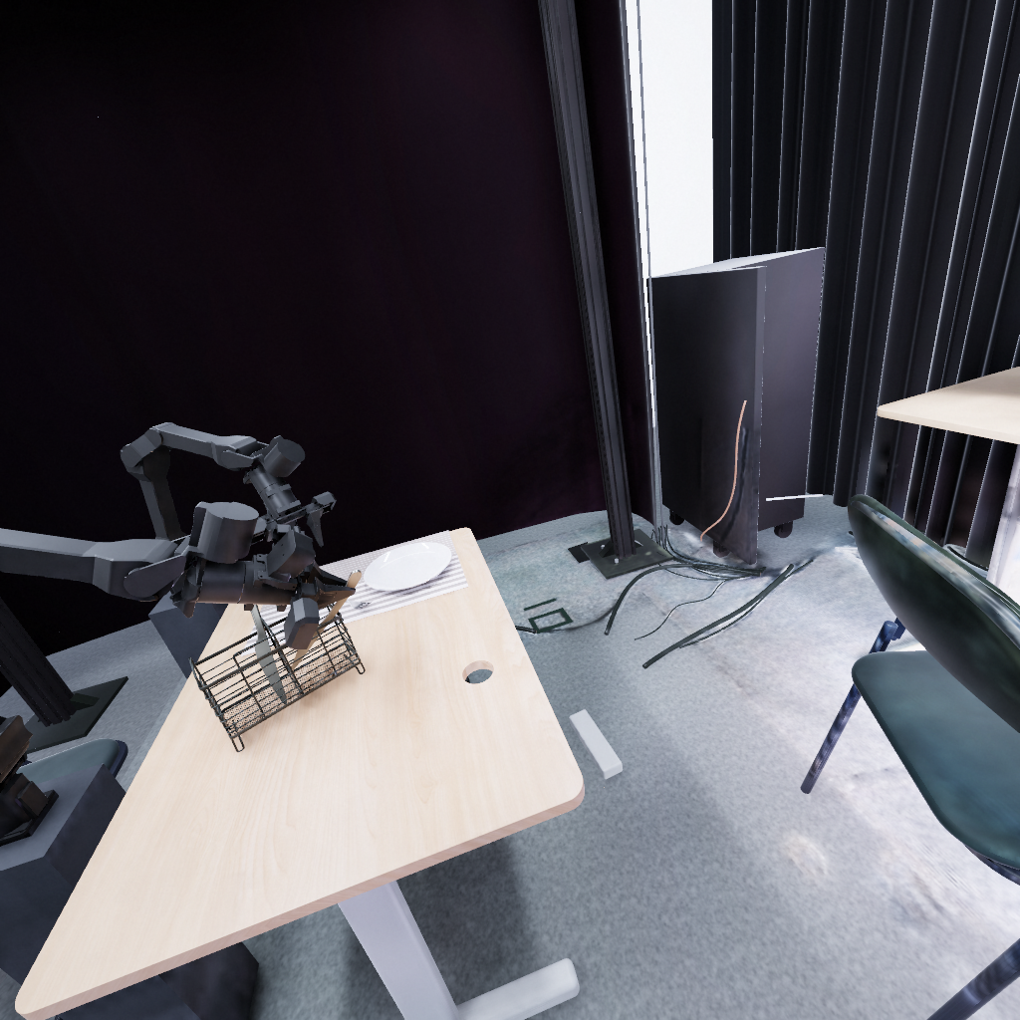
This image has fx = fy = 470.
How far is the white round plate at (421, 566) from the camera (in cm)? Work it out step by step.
Actual span ~ 20.2 cm
Edge pixels: (364, 581), (451, 552)
Apparent span = sqrt((451 - 364)**2 + (581 - 552)**2) = 92 px
Distance from the camera = focal length * actual span / apparent span = 470 * 20.2 / 92 = 103.2 cm
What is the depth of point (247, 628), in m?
0.991
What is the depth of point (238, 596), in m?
0.604
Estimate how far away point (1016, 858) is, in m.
0.547
